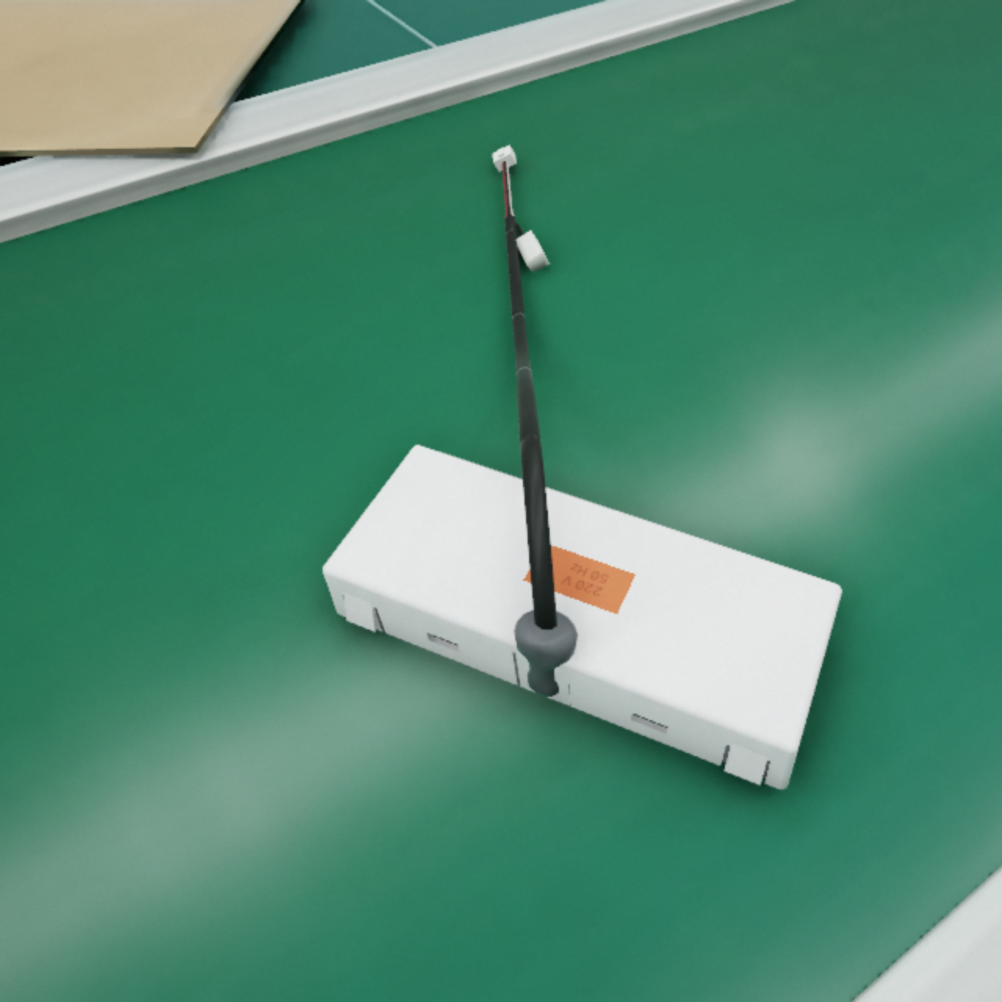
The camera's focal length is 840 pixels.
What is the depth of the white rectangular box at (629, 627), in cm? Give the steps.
True size ≈ 12.9 cm
Edges: (347, 534), (814, 689)
Apparent size = √((814 − 347)² + (689 − 534)²) = 492 px
Distance from the camera = focal length × true size / apparent size = 840 × 12.9 / 492 = 22.0 cm
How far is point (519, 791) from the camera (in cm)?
21.0
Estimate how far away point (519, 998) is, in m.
0.182
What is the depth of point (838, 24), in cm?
49.4
